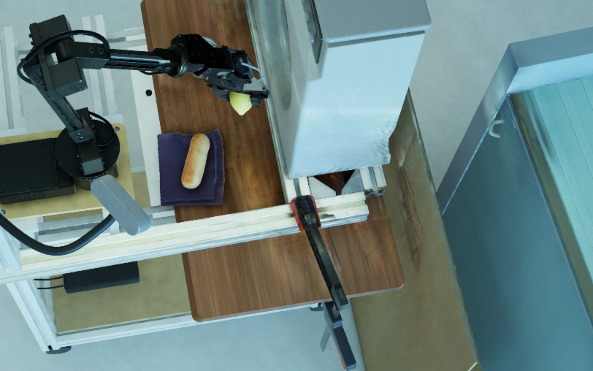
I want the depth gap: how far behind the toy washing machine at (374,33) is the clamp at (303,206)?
About 35 cm
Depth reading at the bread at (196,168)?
About 181 cm
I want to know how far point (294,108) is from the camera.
About 164 cm
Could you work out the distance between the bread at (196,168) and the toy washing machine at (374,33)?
About 50 cm
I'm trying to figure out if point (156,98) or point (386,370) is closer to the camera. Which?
Point (156,98)
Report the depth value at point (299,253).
About 181 cm
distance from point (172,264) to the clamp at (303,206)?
About 72 cm
